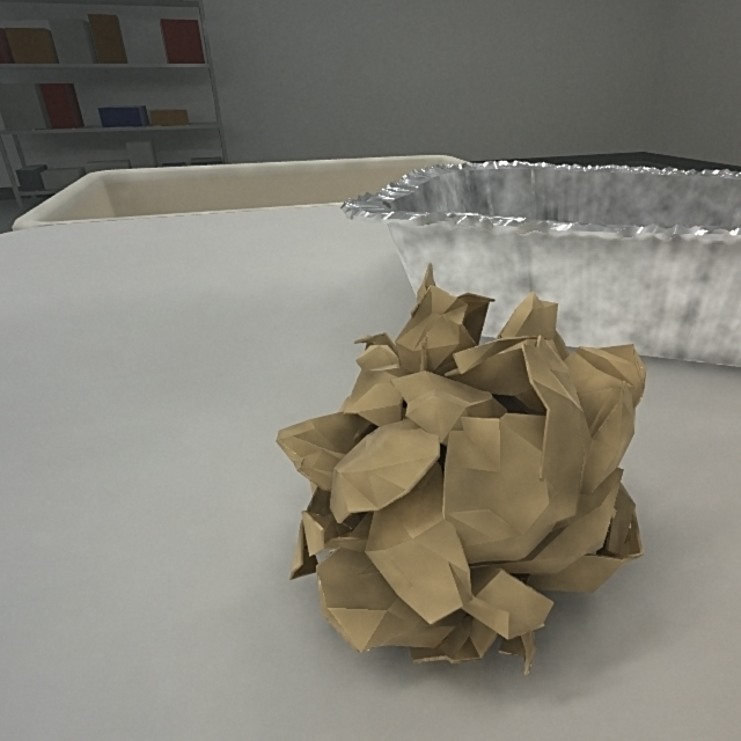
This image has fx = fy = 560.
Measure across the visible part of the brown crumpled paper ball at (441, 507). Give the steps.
Real span ≈ 6.5 cm
Edge pixels: (331, 624), (594, 348)
Span in pixels = √((594 − 331)² + (624 − 348)²) = 381 px
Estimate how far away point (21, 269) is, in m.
0.305
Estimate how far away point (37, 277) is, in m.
0.292
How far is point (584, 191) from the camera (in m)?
0.288
